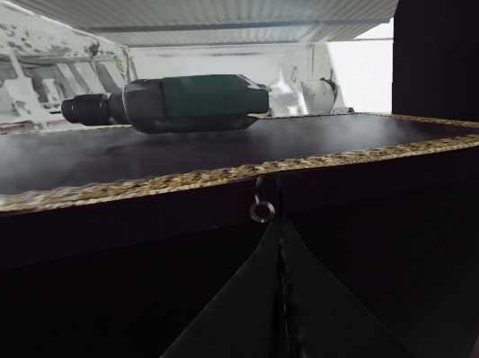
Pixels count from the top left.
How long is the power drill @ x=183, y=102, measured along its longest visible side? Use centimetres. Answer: I'd guess 26.7cm.
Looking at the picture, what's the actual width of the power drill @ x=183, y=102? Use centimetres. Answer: 6.1cm or so.
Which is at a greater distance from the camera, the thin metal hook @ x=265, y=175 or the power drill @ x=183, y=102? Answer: The power drill.
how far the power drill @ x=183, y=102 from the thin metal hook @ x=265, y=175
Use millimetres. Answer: approx 193mm
